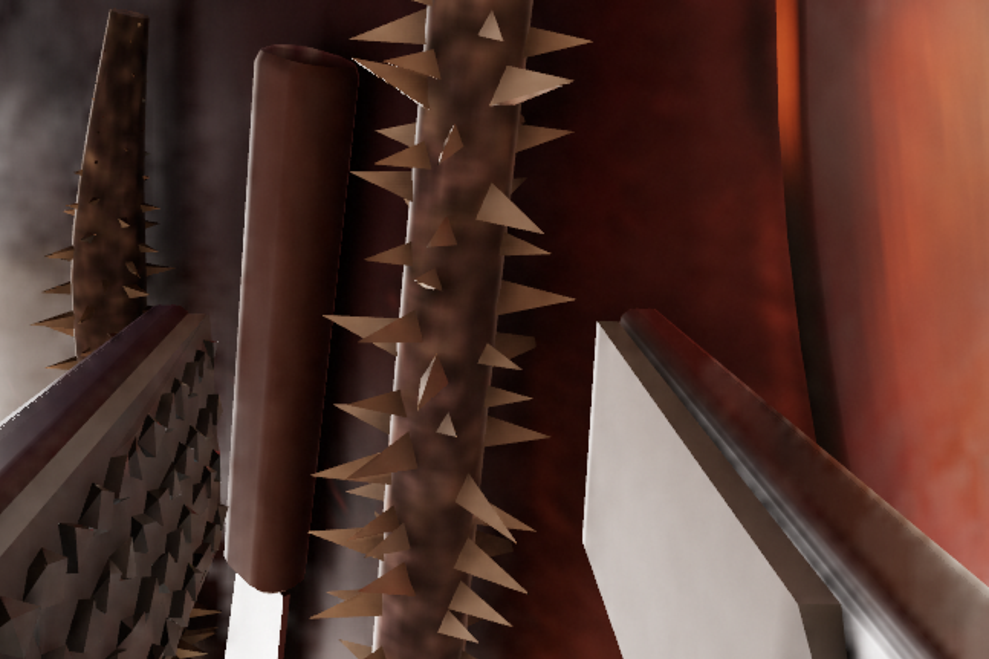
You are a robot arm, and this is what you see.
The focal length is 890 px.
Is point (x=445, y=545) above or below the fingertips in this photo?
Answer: In the photo, point (x=445, y=545) is below the fingertips.
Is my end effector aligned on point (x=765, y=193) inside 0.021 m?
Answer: no
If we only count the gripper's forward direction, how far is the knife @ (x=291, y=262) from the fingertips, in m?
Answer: 0.050 m or so.
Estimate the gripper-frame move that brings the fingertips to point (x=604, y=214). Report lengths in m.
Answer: Travel 0.024 m right, 0.019 m up and 0.022 m forward.
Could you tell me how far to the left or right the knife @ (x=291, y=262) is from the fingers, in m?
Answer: Something like 0.018 m left.
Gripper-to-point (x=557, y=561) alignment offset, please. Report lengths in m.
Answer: The offset is 0.021 m right and 0.030 m down.
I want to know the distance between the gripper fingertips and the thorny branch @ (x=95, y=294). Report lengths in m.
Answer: It's 0.106 m.
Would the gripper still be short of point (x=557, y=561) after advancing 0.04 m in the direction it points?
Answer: no
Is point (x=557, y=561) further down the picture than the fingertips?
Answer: Yes.
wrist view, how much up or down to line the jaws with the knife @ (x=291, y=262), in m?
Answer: You need 0.007 m up.
